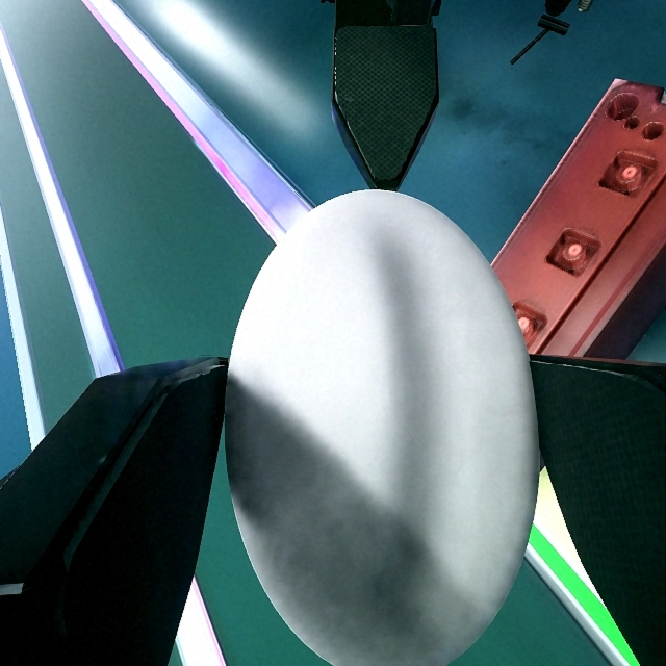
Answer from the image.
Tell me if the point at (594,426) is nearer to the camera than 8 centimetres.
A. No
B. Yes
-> B
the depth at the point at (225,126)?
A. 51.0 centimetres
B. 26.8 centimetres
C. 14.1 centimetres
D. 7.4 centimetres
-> A
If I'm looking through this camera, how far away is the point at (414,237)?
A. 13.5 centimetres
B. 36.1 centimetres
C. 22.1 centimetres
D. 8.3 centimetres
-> D
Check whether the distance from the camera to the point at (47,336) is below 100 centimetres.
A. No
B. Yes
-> B
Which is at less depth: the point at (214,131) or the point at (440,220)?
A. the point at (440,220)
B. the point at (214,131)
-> A
